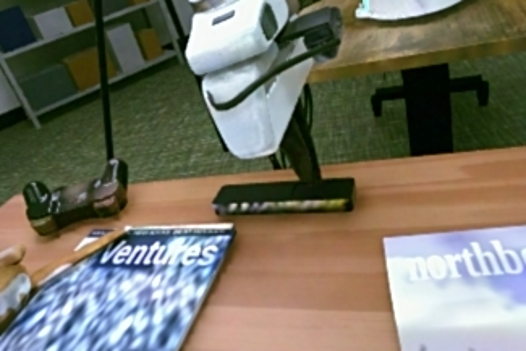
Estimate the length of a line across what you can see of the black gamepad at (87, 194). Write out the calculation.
Actual size ≈ 14.1 cm
Endpoints: (26, 212), (127, 183)
Apparent size = √((127 − 26)² + (212 − 183)²) = 105 px
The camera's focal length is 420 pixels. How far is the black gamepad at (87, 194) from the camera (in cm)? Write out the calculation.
Distance = focal length × actual size ÷ apparent size = 420 × 14.1 ÷ 105 = 56.4 cm
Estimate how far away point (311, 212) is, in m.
0.460
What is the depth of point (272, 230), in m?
0.457
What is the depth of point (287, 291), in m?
0.375
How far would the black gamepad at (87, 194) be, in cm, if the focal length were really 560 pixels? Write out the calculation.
Distance = focal length × actual size ÷ apparent size = 560 × 14.1 ÷ 105 = 75.2 cm
